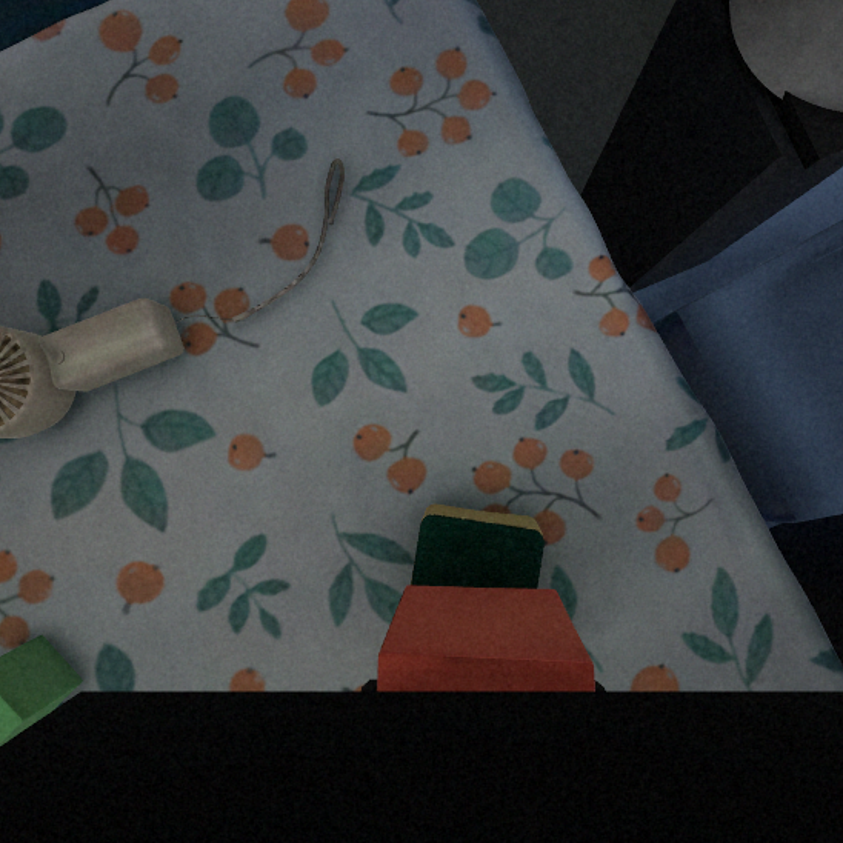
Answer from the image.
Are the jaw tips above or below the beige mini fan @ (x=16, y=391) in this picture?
below
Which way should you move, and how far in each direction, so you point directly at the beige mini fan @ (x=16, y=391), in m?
left by 0.254m; up by 0.125m
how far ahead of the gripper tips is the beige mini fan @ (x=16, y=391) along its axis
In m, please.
0.060m
